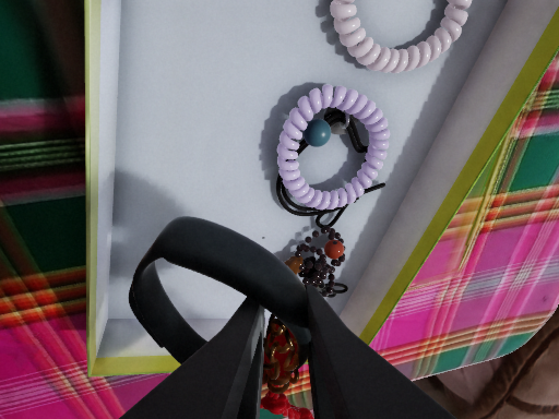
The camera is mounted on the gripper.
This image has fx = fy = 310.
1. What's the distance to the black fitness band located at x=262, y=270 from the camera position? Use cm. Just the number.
9.1
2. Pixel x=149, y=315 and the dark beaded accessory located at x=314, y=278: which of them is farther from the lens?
dark beaded accessory located at x=314, y=278
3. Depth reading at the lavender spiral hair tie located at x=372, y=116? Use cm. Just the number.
13.2
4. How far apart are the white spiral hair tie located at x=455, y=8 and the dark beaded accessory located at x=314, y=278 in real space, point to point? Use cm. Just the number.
13.8
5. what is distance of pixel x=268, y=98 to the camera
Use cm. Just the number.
13.0
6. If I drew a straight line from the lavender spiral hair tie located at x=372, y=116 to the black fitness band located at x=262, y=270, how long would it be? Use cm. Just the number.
8.4
